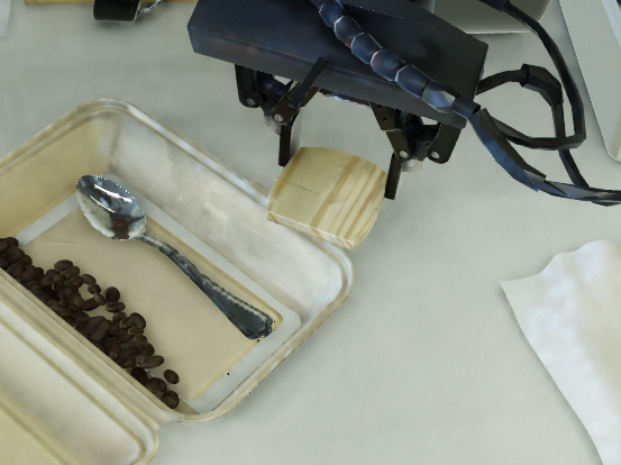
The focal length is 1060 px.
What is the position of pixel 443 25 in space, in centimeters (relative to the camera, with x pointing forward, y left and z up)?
(47.7, -6.0, 9.4)

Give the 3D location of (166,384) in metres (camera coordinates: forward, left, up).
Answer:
(0.647, 0.086, -0.091)

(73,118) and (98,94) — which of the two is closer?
(73,118)

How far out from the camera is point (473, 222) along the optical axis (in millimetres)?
742

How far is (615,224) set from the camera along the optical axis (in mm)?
749

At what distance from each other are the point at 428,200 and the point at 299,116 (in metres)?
0.150

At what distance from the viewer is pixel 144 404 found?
1.923 ft

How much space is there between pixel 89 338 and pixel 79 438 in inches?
3.24

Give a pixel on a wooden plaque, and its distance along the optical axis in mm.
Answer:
(328, 207), 631 mm

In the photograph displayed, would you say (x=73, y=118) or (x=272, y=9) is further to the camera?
(x=73, y=118)

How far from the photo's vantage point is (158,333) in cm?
66.8

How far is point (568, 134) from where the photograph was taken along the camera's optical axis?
31.68 inches

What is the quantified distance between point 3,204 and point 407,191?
0.903 ft

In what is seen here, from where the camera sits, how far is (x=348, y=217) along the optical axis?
627mm

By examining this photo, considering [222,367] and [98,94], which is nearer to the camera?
[222,367]

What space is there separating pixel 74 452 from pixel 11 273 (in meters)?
0.142

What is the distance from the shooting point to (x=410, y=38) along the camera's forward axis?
47.0cm

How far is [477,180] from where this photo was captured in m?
0.769
